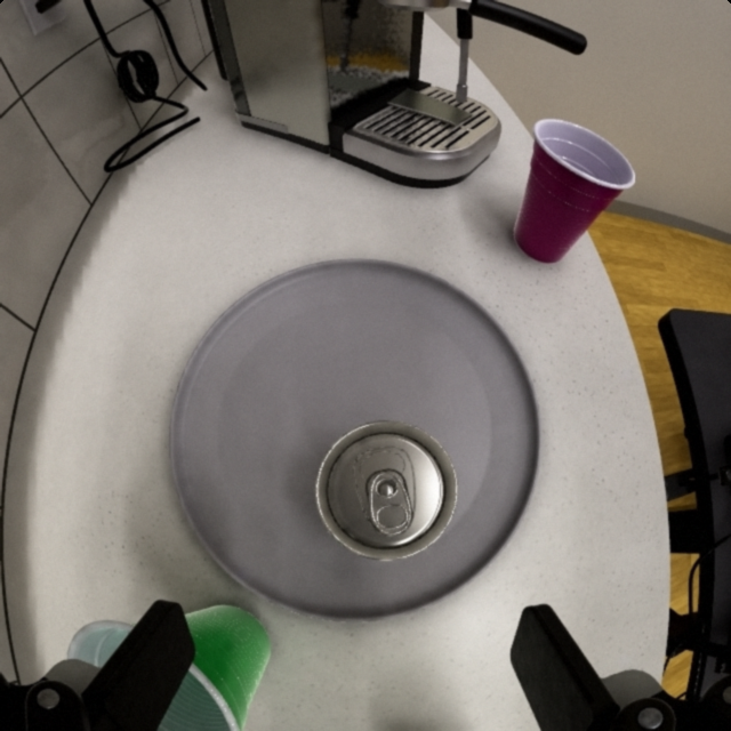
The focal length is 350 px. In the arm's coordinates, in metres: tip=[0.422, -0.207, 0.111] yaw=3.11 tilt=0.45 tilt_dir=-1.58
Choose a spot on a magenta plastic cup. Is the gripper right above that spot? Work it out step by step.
Magenta plastic cup: at (570, 198)
Going straight down, the gripper lands at: (361, 552)
Gap right in the picture ≈ 0.158 m
Gap up in the picture ≈ 0.229 m
Picture right, in the arm's axes = (cos(yaw), sin(yaw)) = (cos(3.11), sin(3.11)) = (-1.000, 0.032)
Picture up, in the arm's axes = (-sin(yaw), cos(yaw)) = (-0.032, -1.000)
Move = gap right × picture right + gap up × picture up = 0.158 × (-1.000, 0.032) + 0.229 × (-0.032, -1.000) = (-0.165, -0.224) m
New position = tip + move = (0.422, -0.207) + (-0.165, -0.224) = (0.257, -0.431) m
Distance to move = √((-0.165)² + (-0.224)²) = 0.278 m
Lined up (within 0.02 m)? 0.278 ≥ 0.02, so no
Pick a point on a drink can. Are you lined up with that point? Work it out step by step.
Drink can: at (371, 466)
Going straight down, the gripper lands at: (361, 552)
Gap right in the picture ≈ 0.007 m
Gap up in the picture ≈ 0.046 m
Picture right, in the arm's axes = (cos(yaw), sin(yaw)) = (cos(3.11), sin(3.11)) = (-1.000, 0.032)
Picture up, in the arm's axes = (-sin(yaw), cos(yaw)) = (-0.032, -1.000)
Move = gap right × picture right + gap up × picture up = 0.007 × (-1.000, 0.032) + 0.046 × (-0.032, -1.000) = (-0.008, -0.046) m
New position = tip + move = (0.422, -0.207) + (-0.008, -0.046) = (0.414, -0.253) m
Distance to move = √((-0.008)² + (-0.046)²) = 0.047 m
Lined up (within 0.02 m)? 0.047 ≥ 0.02, so no
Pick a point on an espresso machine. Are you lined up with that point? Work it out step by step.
Espresso machine: at (329, 95)
Going straight down, the gripper lands at: (361, 552)
Gap right in the picture ≈ -0.033 m
Gap up in the picture ≈ 0.403 m
Picture right, in the arm's axes = (cos(yaw), sin(yaw)) = (cos(3.11), sin(3.11)) = (-1.000, 0.032)
Picture up, in the arm's axes = (-sin(yaw), cos(yaw)) = (-0.032, -1.000)
Move = gap right × picture right + gap up × picture up = -0.033 × (-1.000, 0.032) + 0.403 × (-0.032, -1.000) = (0.020, -0.404) m
New position = tip + move = (0.422, -0.207) + (0.020, -0.404) = (0.442, -0.611) m
Distance to move = √(0.020² + (-0.404)²) = 0.404 m
Lined up (within 0.02 m)? 0.404 ≥ 0.02, so no
